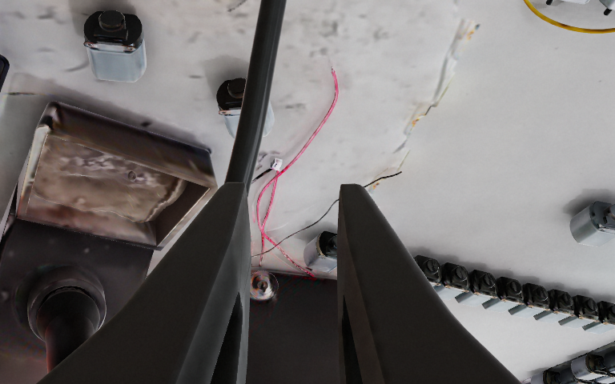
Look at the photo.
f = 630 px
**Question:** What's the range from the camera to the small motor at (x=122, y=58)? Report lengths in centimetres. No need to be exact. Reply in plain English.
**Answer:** It's 21cm away.

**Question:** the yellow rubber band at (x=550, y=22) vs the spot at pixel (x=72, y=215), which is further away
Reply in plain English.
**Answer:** The spot at pixel (x=72, y=215).

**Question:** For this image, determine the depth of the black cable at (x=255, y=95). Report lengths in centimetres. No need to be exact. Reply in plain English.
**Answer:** Its depth is about 12cm.

